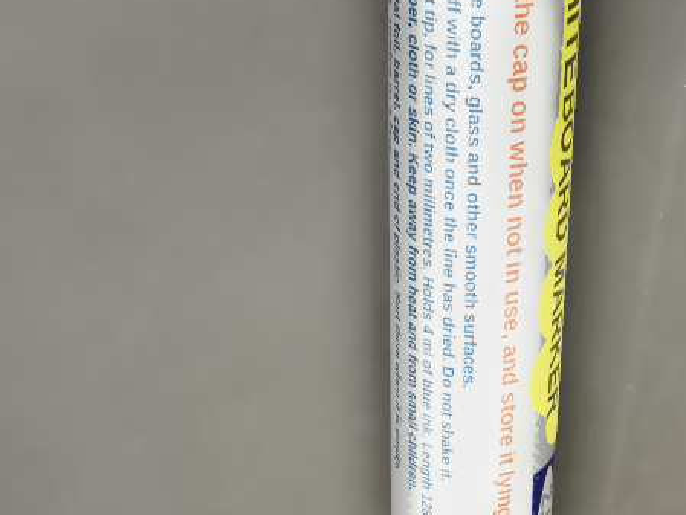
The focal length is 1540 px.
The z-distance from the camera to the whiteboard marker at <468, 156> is 5.6 inches.
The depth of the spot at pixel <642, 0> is 6.0 inches.
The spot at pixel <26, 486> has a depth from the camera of 7.3 inches.
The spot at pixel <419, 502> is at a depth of 6.4 inches.
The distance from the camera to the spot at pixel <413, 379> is 6.2 inches.
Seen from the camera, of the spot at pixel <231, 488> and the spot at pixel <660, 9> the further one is the spot at pixel <231, 488>.
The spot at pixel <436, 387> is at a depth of 6.1 inches.
